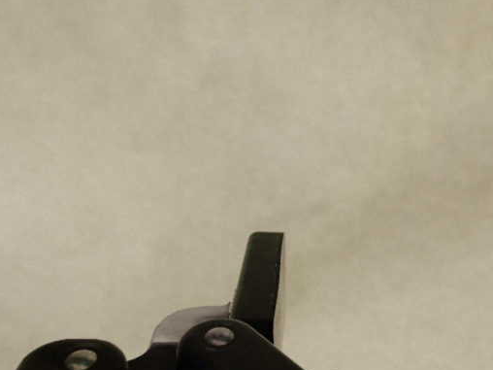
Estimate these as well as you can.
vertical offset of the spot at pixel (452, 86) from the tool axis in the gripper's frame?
1.4 cm up.
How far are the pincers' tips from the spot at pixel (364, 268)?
Roughly 11.9 cm.
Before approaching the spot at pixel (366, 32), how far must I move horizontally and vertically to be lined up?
2.0 cm to the left and 3.3 cm up.
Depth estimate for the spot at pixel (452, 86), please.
Roughly 25.9 cm.
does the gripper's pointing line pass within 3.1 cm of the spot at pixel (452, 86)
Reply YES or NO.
YES.
